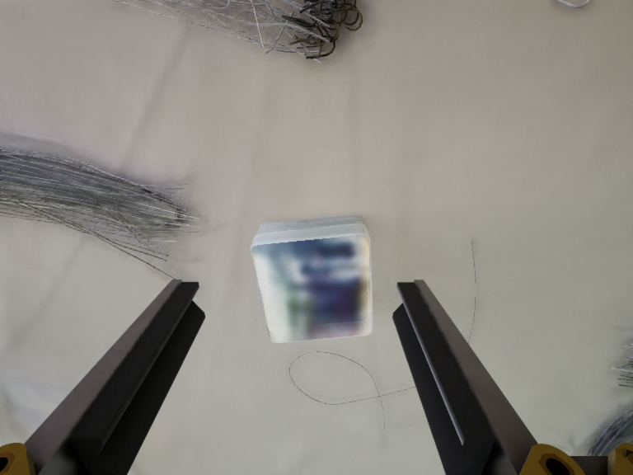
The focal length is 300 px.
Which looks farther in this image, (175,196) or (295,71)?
(175,196)

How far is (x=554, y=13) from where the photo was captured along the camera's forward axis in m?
0.146

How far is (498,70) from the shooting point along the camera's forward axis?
0.156m

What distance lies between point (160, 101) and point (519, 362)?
1.045 feet

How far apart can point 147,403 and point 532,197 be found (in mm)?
222

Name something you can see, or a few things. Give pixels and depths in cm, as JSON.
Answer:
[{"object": "small rounded box", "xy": [302, 305], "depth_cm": 18.5}, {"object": "flat rectangular box", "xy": [264, 226], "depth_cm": 18.5}]

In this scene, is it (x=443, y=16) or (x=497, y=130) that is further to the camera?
(x=497, y=130)

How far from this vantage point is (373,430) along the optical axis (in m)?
0.284

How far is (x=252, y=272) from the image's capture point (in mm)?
211

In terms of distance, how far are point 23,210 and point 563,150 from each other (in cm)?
33.3

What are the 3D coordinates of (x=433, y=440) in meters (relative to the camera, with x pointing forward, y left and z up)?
(0.291, -0.113, -0.197)

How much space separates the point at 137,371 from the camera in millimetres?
90

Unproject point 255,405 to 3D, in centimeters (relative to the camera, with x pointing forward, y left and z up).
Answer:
(27.1, 5.5, -15.2)

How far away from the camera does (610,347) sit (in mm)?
237

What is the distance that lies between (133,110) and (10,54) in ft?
0.207

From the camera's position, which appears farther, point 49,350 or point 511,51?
point 49,350

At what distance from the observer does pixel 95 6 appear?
0.146 meters

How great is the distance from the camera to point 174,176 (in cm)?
18.2
